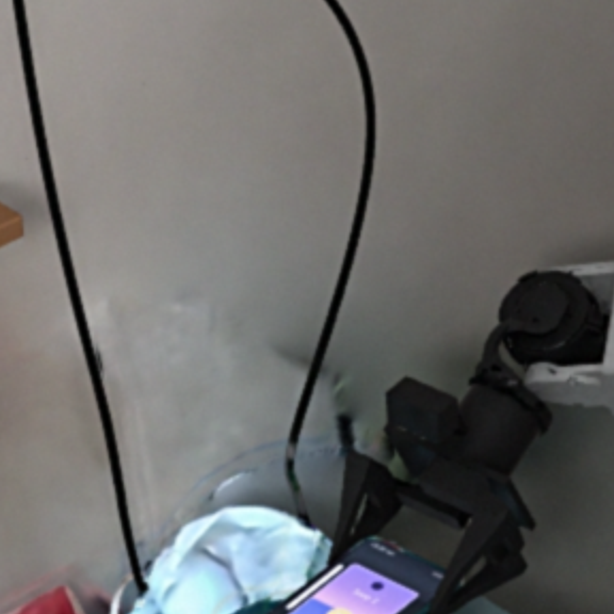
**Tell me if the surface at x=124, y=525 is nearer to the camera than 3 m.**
Yep

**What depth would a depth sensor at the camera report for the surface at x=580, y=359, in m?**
2.23 m

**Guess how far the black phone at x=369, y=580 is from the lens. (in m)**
2.18 m

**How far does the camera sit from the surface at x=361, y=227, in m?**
2.21 m

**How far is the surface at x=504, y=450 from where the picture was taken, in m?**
2.19 m

